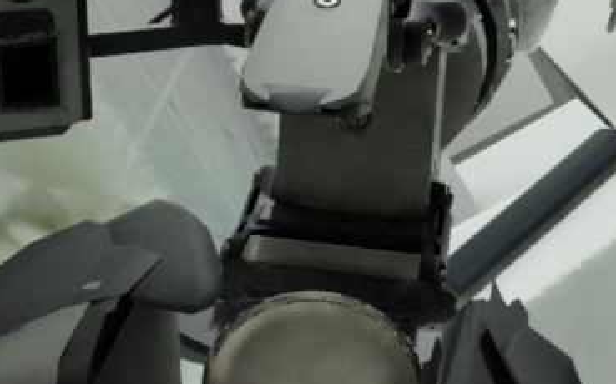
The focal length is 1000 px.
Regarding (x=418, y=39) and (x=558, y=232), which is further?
(x=558, y=232)

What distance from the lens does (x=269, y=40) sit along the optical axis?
0.561ft

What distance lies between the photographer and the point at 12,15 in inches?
10.12

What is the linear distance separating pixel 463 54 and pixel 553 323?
10.89 inches

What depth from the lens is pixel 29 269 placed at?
0.309 ft

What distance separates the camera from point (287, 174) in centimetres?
24.1

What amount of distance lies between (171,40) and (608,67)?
1352 millimetres

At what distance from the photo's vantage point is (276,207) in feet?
0.78

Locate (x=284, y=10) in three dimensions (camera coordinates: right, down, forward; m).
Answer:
(-0.004, -0.032, 0.178)

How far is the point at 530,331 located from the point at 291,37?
7.6 centimetres

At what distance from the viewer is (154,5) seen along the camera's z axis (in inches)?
32.33

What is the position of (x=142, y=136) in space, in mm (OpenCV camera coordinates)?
(-105, -35, 633)

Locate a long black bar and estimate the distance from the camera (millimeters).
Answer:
(590, 152), 613 millimeters

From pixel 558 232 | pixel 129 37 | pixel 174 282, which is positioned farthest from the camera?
pixel 558 232

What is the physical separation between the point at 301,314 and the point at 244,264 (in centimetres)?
8.3

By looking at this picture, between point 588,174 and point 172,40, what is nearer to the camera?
point 172,40

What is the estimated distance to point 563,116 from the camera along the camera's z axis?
1.52 meters

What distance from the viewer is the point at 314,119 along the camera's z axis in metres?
0.24
